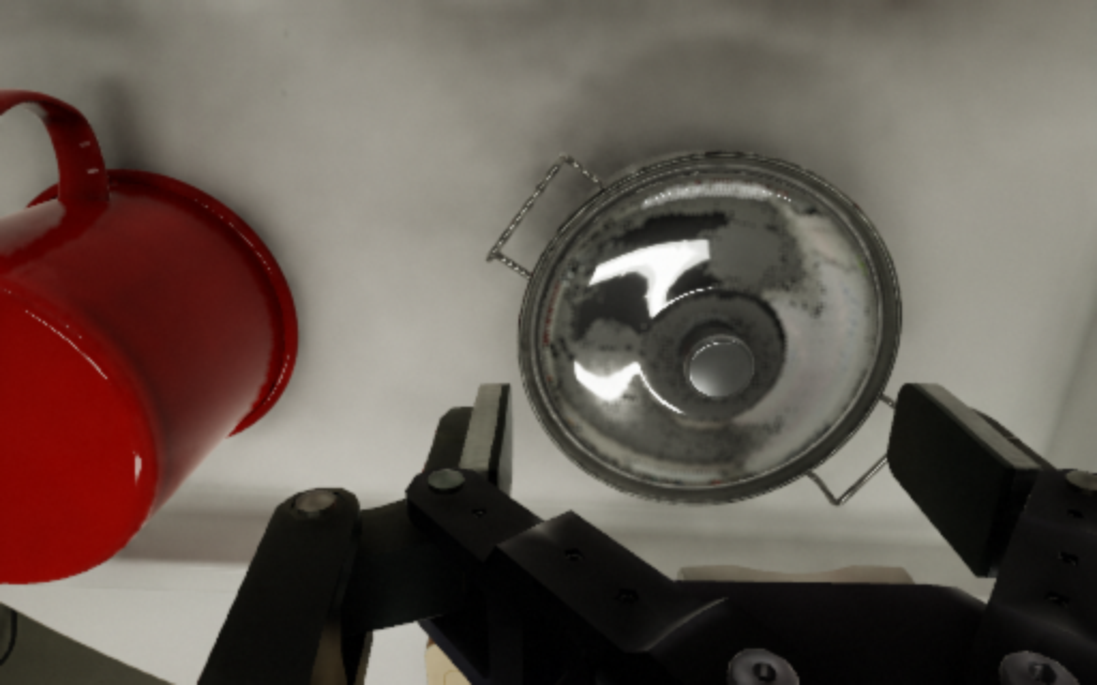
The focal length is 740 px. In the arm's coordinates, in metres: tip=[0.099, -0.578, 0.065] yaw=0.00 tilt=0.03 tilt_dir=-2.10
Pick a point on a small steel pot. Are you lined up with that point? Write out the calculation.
Small steel pot: pixel (838, 437)
Spot straight below the gripper: (680, 367)
Offset right in the picture: about 0.047 m
Offset up in the picture: about -0.024 m
Picture right, in the arm's axes = (cos(yaw), sin(yaw)) = (cos(0.00), sin(0.00)) = (1.000, 0.000)
Picture up, in the arm's axes = (-sin(yaw), cos(yaw)) = (0.000, 1.000)
Move = offset right * picture right + offset up * picture up = 0.047 * (1.000, 0.000) + (-0.024) * (0.000, 1.000) = (0.047, -0.024) m
Goal = tip + move = (0.099, -0.578) + (0.047, -0.024) = (0.146, -0.602) m
Distance to move = sqrt(0.047^2 + (-0.024)^2) = 0.053 m
Lined up (within 0.02 m)? 0.053 >= 0.02, so no
